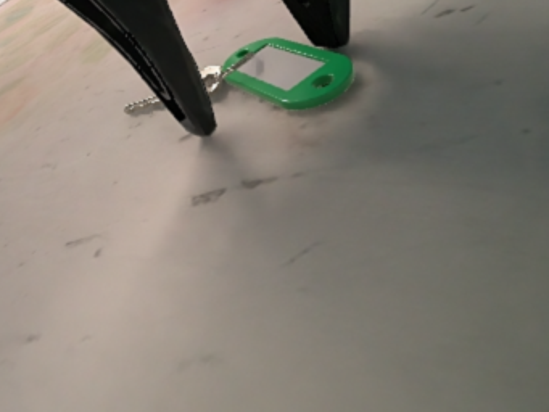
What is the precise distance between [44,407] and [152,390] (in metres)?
0.023

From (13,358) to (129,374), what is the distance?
0.032 meters

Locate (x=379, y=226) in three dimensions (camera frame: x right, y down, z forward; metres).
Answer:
(0.018, 0.003, 0.097)

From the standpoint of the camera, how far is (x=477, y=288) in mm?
81

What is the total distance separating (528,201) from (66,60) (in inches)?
9.22

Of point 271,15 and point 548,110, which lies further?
point 271,15

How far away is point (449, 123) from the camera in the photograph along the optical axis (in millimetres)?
111

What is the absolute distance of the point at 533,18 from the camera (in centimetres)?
12.7

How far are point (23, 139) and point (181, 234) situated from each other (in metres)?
0.119

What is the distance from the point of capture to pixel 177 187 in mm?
129

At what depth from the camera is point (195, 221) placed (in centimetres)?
11.7

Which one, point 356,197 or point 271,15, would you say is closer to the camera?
point 356,197

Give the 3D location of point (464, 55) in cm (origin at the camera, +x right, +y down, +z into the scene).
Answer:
(4.2, -3.5, 12.6)

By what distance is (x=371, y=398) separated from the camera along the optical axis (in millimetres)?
74

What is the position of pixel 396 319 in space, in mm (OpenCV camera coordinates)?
(18, 17, 82)

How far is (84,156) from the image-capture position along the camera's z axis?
0.163 metres

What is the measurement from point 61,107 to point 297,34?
4.08 inches

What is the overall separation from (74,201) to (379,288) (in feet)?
0.309

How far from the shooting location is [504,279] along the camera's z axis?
0.081m

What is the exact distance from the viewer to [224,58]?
0.177 meters
